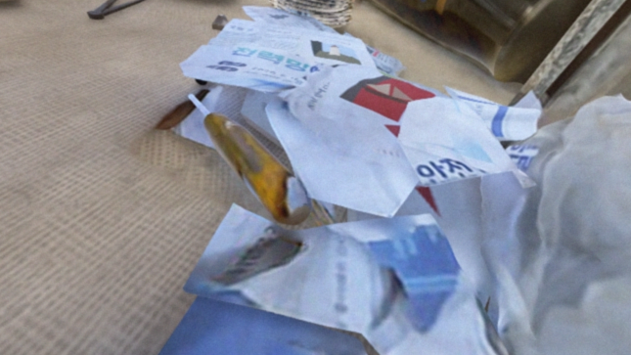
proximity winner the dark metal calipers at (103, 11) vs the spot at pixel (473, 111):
The spot at pixel (473, 111).
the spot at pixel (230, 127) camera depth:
20.8 cm.
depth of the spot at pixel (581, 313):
10.7 cm.
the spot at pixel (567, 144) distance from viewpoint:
14.8 cm.
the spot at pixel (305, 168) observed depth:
17.2 cm.
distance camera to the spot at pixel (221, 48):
32.6 cm.
